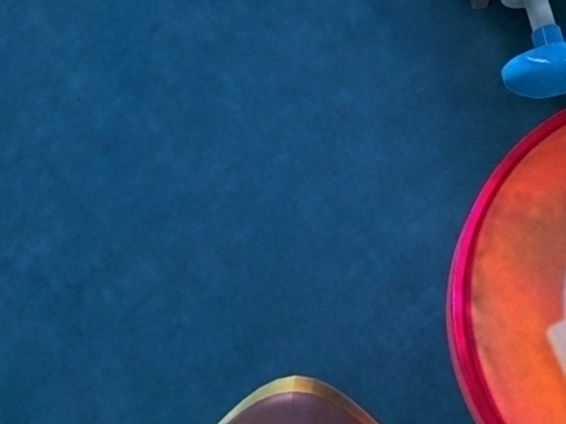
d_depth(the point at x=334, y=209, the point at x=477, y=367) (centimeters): 13.9
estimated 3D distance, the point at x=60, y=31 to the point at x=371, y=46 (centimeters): 14.3
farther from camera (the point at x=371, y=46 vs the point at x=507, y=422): point at x=371, y=46
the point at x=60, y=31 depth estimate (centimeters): 34.4
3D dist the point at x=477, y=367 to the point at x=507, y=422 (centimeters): 1.3
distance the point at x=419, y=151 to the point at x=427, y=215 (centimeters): 2.9
